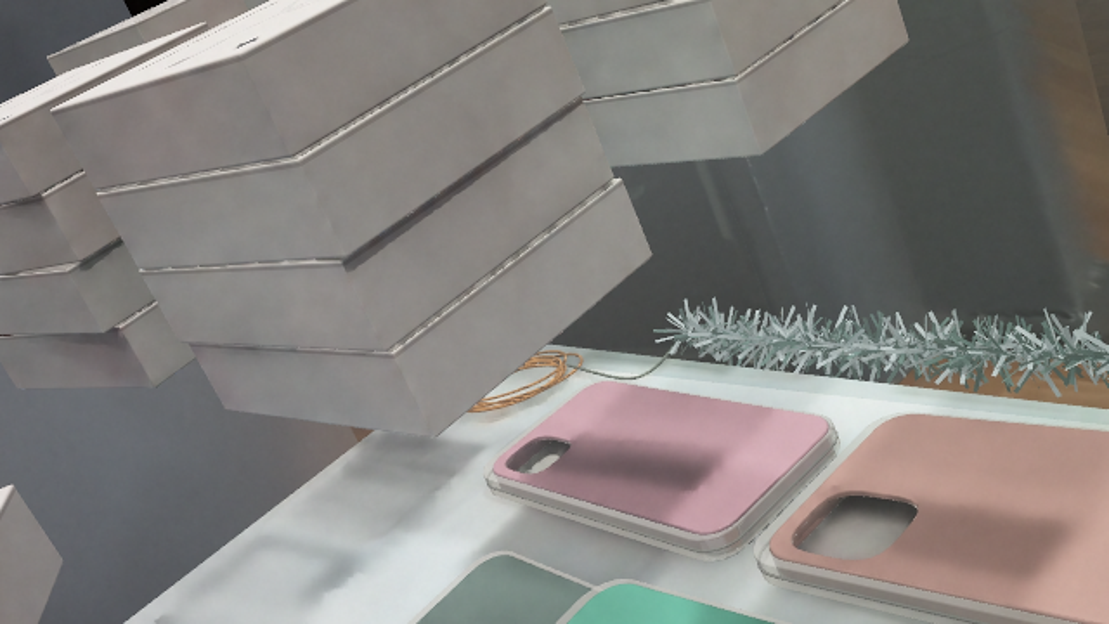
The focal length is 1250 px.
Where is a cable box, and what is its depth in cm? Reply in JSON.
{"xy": [404, 394], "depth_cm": 22.7}
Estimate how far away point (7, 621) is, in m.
0.21
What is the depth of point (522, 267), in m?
0.24
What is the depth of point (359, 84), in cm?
21.7
